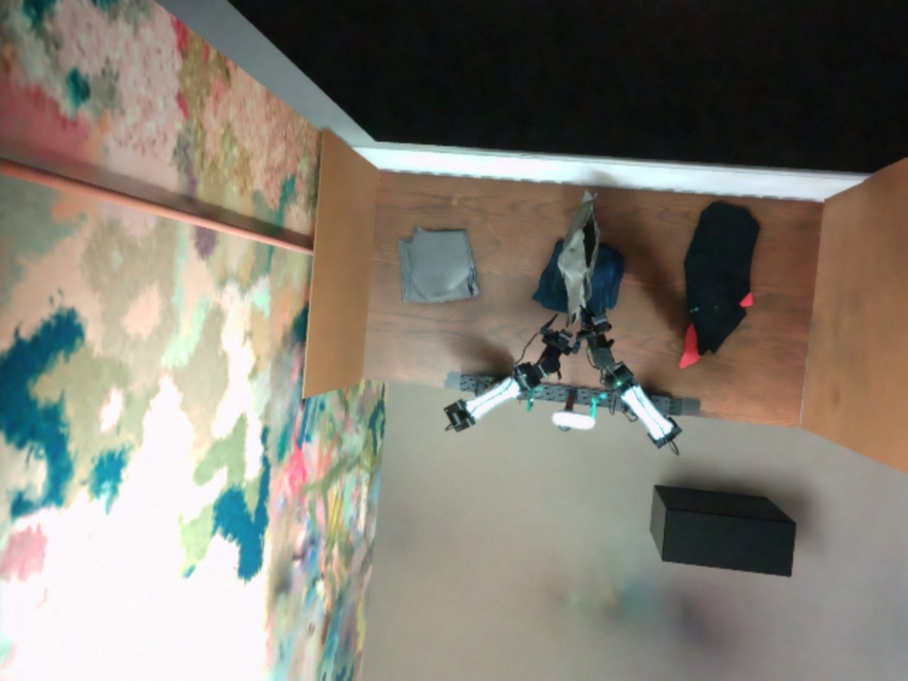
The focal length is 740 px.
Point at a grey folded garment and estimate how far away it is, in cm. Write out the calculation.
Position in the image: (433, 280)
Edges: (400, 266), (473, 260)
Apparent size = √((473 − 400)² + (266 − 260)²) = 73 px
Actual size ≈ 28.1 cm
Distance from the camera = focal length × actual size / apparent size = 740 × 28.1 / 73 = 284.8 cm
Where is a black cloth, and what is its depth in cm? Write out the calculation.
Position in the image: (718, 236)
Edges: (704, 352), (728, 205)
Apparent size = √((728 − 704)² + (352 − 205)²) = 149 px
Actual size ≈ 52.6 cm
Distance from the camera = focal length × actual size / apparent size = 740 × 52.6 / 149 = 261.2 cm
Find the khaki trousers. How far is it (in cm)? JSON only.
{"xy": [578, 277], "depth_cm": 234.8}
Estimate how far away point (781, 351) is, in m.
2.620
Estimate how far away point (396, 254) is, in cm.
281.6
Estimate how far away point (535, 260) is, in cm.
273.9
